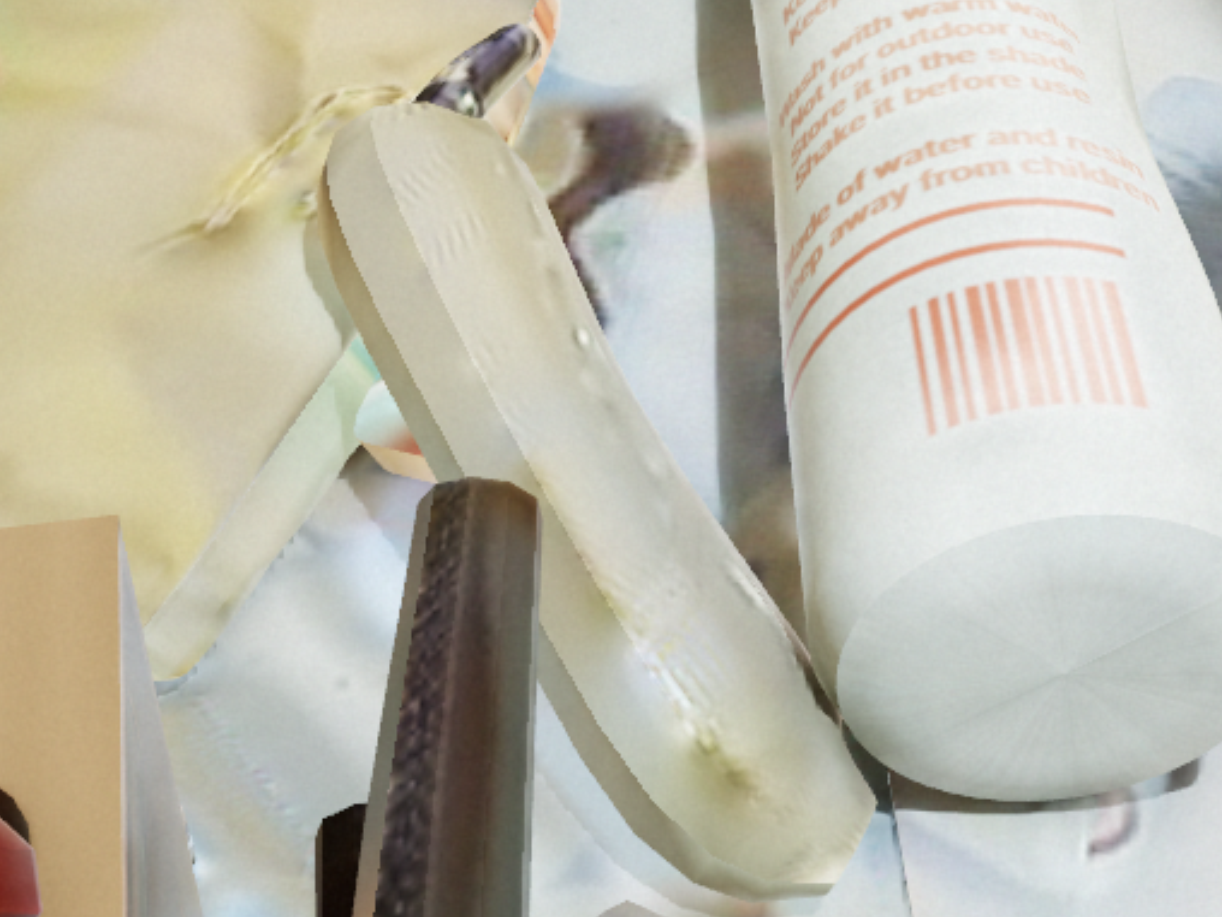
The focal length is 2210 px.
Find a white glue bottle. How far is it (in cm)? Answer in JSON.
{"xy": [1100, 612], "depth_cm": 27.0}
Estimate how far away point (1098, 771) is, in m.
0.29
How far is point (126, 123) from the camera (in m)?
0.36
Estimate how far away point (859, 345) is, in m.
0.29
